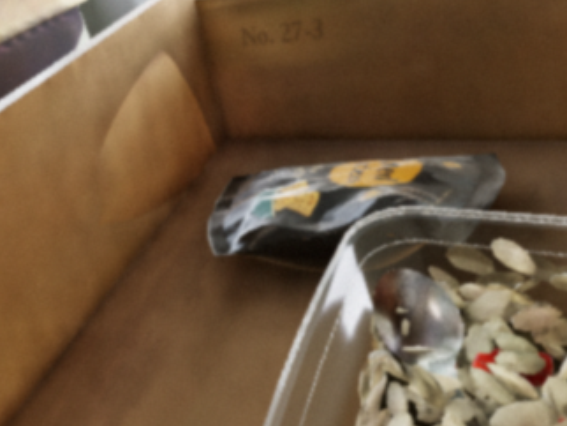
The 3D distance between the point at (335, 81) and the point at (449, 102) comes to 3.3 inches.
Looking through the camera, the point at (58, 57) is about 17.3 inches away.
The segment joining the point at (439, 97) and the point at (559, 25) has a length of 2.9 inches.
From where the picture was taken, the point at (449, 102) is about 14.5 inches away.
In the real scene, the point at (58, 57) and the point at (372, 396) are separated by 17.3 inches, point to point.
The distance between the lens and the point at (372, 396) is 6.7 inches.
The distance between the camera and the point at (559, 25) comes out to 12.8 inches.
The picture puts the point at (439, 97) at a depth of 14.5 inches.
